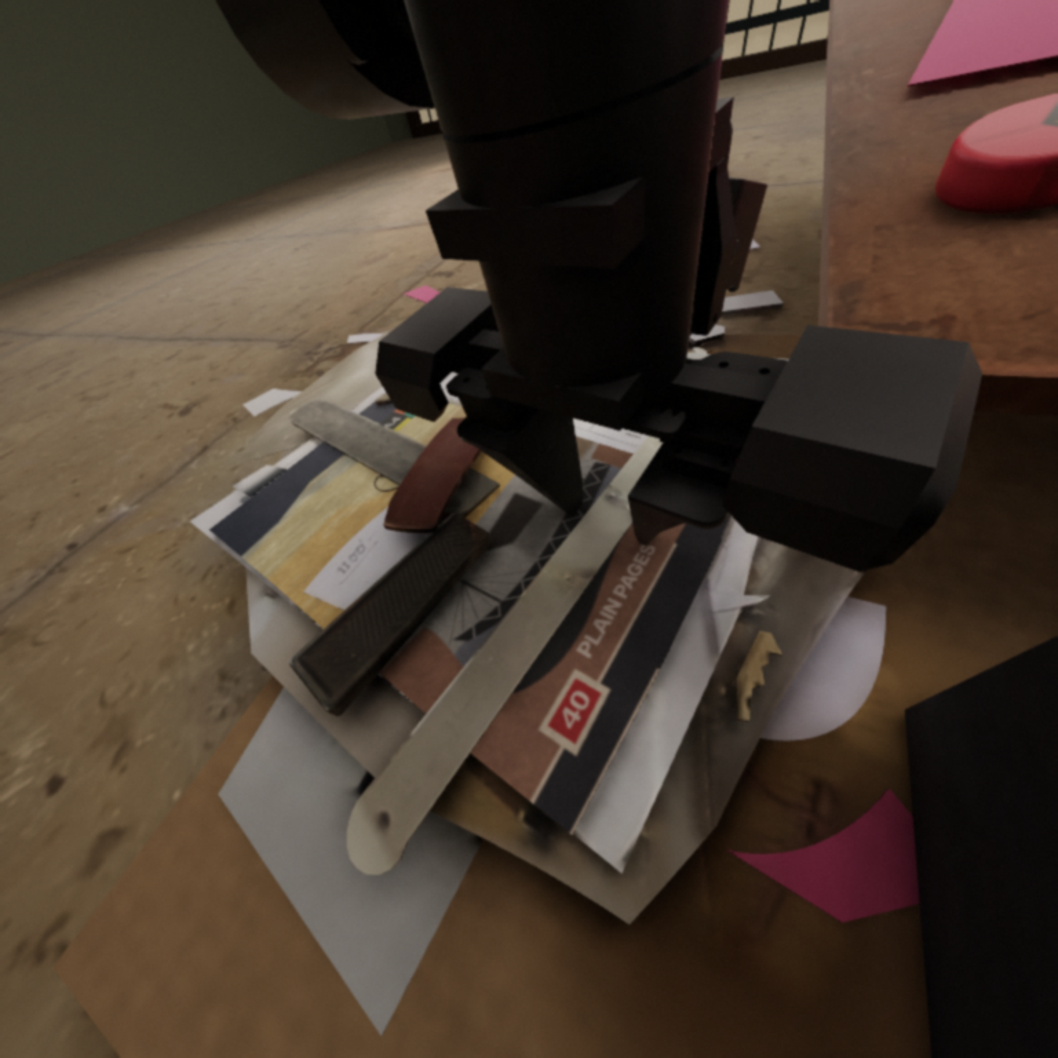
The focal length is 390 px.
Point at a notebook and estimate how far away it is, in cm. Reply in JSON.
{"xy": [565, 726], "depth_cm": 14.8}
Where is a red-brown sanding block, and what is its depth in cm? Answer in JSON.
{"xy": [431, 480], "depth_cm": 22.9}
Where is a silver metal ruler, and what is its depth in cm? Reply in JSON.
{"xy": [390, 816], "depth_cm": 13.8}
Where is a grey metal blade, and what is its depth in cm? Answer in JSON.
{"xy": [358, 437], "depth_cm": 29.3}
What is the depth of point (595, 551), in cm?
19.4
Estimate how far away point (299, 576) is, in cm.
21.8
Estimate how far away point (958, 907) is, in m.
0.11
